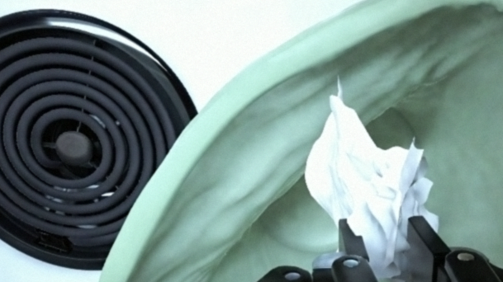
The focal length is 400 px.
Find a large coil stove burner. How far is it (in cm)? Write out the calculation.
Position in the image: (68, 148)
Endpoints: (85, 42), (85, 245)
Size in the image = 245 − 42 = 203 px
Physical size ≈ 19.0 cm
Distance from the camera = focal length × physical size ÷ size in the image = 400 × 19.0 ÷ 203 = 37.4 cm
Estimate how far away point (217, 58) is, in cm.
35.5
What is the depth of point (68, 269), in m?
0.416
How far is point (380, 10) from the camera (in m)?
0.172
